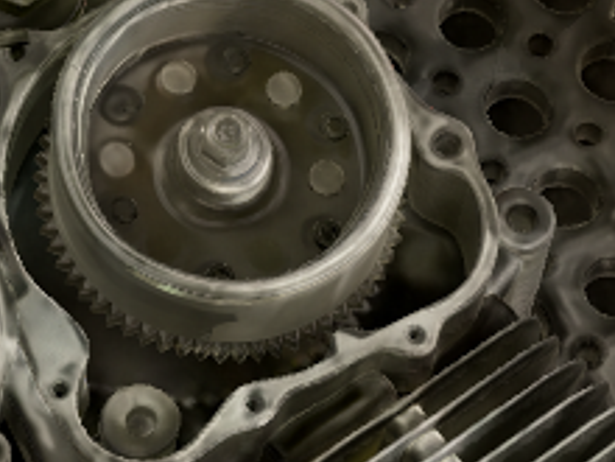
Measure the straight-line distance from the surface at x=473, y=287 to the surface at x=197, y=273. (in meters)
About 0.09 meters.
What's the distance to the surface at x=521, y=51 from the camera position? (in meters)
About 2.01 meters.
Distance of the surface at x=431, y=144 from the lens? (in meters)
About 1.74 meters.
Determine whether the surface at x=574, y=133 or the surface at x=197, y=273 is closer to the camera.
The surface at x=197, y=273.
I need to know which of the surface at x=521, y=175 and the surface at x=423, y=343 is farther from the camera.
The surface at x=521, y=175.
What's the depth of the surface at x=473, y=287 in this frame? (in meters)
About 1.72 meters.
